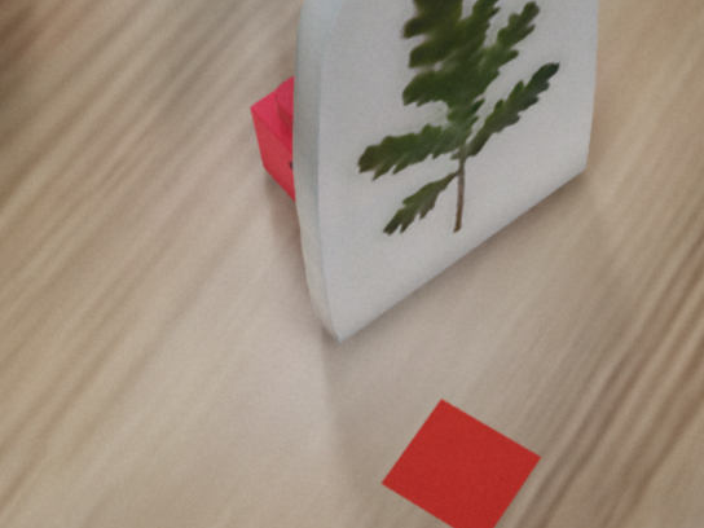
Estimate the camera's range to the white card at column 410, row 1.
A: 4in
B: 9in
B
Compute the depth of pixel column 172, row 443 in camera coordinates.
A: 11in
B: 8in
A
Is pixel column 212, row 25 in front of pixel column 405, row 483, as seen from the camera?
A: Yes
B: No
B
distance the white card at column 410, row 1 and pixel column 526, row 307
A: 3in
B: 2in
A
Find the distance between pixel column 175, row 247 and the camera.
A: 12in
B: 8in
C: 5in
A
Please determine how far apart pixel column 480, row 488 and pixel column 212, row 25 are.
A: 4in
B: 11in
C: 18in
D: 7in
A
Estimate the camera's range to pixel column 87, row 401.
A: 8in
B: 16in
C: 12in
C
i need the depth for pixel column 480, row 488
A: 5in
B: 11in
C: 8in
B
